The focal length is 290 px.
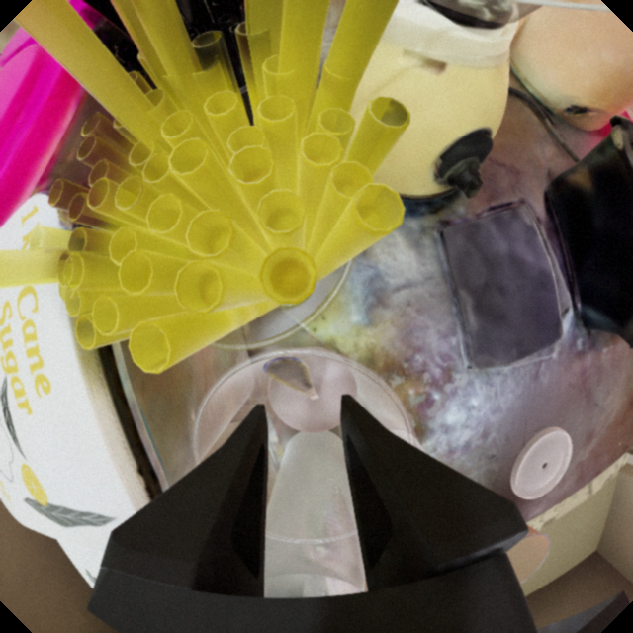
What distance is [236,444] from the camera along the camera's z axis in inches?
2.86

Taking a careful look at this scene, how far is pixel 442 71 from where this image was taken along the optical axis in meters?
0.12

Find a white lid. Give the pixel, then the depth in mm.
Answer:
(541, 482), 247 mm

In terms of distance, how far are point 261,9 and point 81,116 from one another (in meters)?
0.10

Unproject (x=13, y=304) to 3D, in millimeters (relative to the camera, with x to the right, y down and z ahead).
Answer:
(-109, -4, 65)

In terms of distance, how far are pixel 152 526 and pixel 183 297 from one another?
4.3cm

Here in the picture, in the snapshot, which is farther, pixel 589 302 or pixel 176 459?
pixel 589 302

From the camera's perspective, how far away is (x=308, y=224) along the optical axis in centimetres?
9.3

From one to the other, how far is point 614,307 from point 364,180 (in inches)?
13.06

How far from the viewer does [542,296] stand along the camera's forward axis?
0.24 meters

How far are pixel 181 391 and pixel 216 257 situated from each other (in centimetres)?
9.9

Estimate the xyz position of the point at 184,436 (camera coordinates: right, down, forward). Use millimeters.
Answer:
(-58, 52, 112)

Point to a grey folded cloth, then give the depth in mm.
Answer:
(510,315), 245 mm

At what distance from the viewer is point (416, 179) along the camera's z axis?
0.22 m

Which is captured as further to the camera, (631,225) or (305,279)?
(631,225)

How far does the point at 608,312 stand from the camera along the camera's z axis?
0.667 feet

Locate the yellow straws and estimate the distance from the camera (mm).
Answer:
(209, 185), 55 mm

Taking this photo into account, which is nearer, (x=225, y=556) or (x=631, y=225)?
(x=225, y=556)

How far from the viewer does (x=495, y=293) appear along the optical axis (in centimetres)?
24.6

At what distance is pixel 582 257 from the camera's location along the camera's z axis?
23.0 cm
